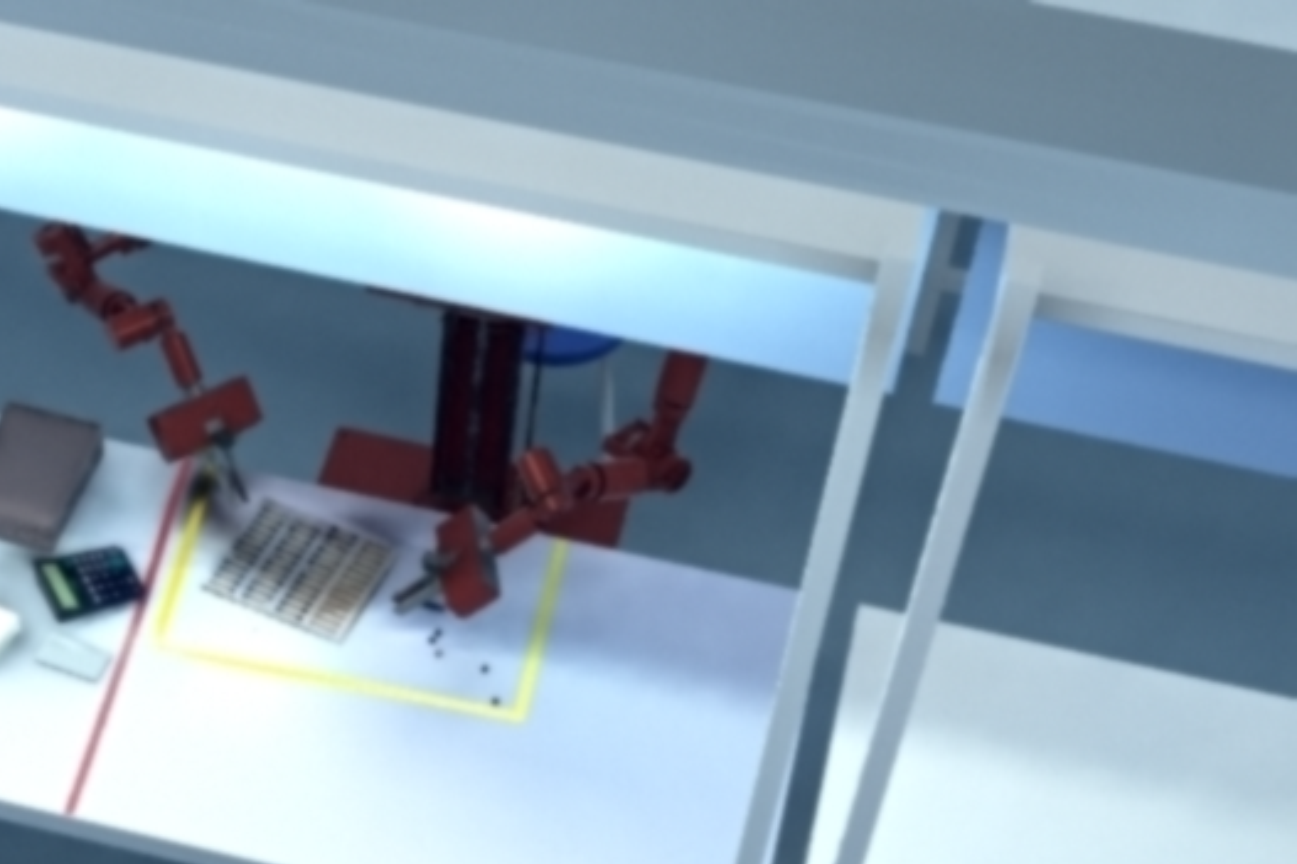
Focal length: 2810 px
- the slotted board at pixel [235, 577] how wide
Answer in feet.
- 0.8 feet
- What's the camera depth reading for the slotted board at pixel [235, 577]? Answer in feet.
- 14.3 feet
